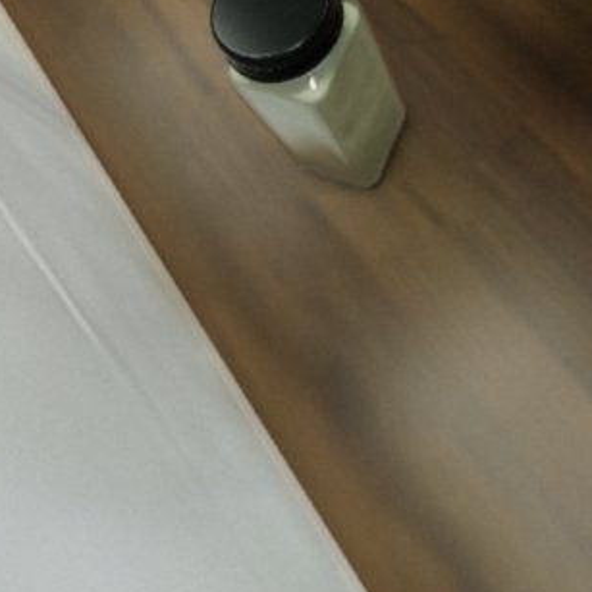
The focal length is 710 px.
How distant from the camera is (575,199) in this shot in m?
0.268

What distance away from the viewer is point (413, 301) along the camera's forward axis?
0.280 meters

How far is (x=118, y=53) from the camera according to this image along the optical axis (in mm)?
354

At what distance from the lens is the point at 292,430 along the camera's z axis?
286 millimetres

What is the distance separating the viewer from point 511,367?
264 millimetres

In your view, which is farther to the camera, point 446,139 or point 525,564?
point 446,139

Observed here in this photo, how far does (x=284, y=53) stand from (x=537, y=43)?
136 millimetres

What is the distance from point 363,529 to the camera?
0.270 meters

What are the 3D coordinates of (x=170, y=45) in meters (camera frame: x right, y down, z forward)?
(-0.062, -0.125, 0.344)

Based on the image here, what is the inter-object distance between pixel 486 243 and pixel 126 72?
19.8cm

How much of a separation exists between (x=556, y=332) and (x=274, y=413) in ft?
0.367

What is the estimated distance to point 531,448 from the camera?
0.257 m

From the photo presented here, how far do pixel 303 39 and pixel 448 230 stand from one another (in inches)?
4.33

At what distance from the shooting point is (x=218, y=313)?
0.306m

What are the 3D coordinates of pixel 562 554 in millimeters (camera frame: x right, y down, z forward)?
(89, 85, 248)

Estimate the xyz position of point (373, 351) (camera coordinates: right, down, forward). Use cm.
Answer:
(3.0, 2.1, 28.2)

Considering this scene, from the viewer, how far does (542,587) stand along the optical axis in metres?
0.248

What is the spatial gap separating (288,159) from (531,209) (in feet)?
0.346

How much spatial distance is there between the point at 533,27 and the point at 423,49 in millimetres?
46
